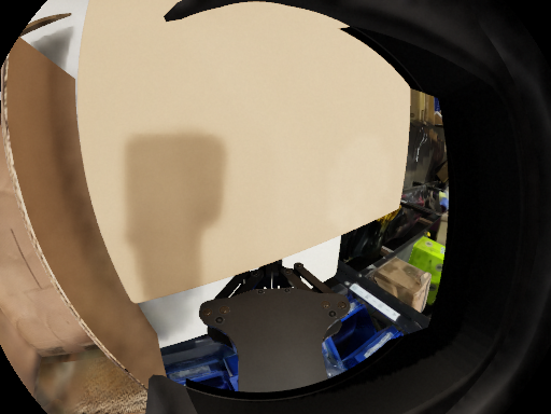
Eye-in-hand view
Of the spot at pixel (149, 104) and the spot at pixel (216, 284), which sits deeper in the scene?
Answer:
The spot at pixel (216, 284) is deeper.
Is the spot at pixel (56, 263) or the spot at pixel (353, 202) the nearer one?
Answer:
It looks like the spot at pixel (56, 263) is nearer.
Which is the far one, the spot at pixel (327, 353) or the spot at pixel (81, 342)?
Answer:
Looks like the spot at pixel (327, 353).
